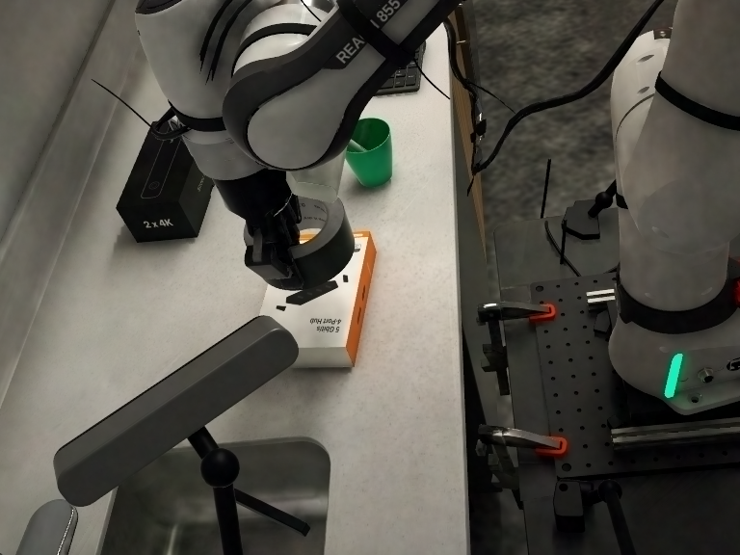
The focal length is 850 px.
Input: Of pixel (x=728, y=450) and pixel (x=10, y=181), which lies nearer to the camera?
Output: I'd say pixel (x=728, y=450).
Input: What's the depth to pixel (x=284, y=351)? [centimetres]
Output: Pixel (x=284, y=351) sits about 57.1 centimetres away.
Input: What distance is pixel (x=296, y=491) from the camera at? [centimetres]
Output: About 110.4 centimetres from the camera.
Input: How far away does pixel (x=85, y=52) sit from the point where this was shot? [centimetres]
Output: About 152.2 centimetres from the camera.
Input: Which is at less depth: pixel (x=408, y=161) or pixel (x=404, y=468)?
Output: Pixel (x=404, y=468) is nearer.
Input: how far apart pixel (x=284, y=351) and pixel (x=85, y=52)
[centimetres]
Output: About 114.5 centimetres apart.
